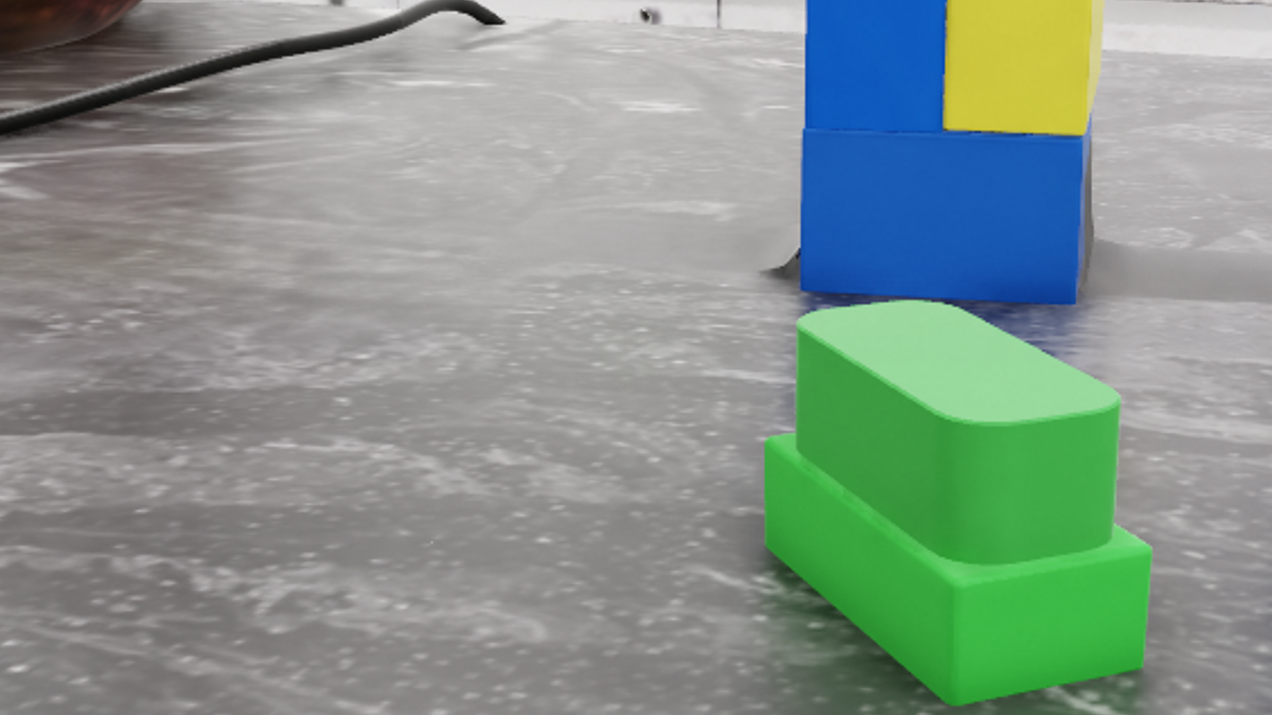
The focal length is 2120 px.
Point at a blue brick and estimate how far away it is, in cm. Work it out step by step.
Location: (855, 233)
Edge pixels: (801, 208), (1091, 208)
Size in the image = 1091 - 801 = 290 px
Real size ≈ 6.6 cm
Distance = focal length · real size / size in the image = 2120 · 6.6 / 290 = 48.2 cm
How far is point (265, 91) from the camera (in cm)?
73.3
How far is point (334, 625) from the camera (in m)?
0.31
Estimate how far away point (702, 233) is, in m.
0.54
